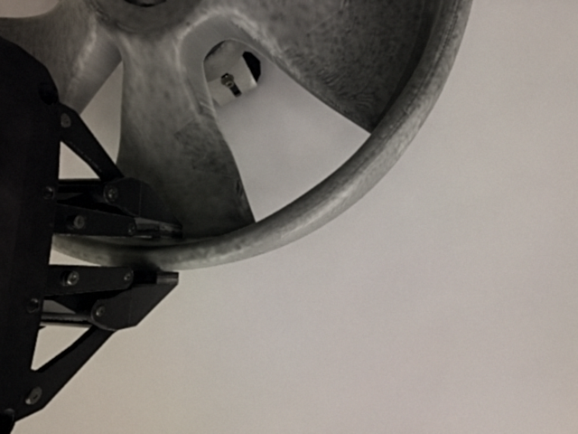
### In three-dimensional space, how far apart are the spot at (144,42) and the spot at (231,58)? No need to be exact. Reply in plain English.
It comes to 5 cm.

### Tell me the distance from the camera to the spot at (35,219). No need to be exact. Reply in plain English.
The depth is 6 cm.

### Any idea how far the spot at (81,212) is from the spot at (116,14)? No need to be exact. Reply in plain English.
About 11 cm.

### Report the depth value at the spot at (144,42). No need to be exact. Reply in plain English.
Estimated at 15 cm.

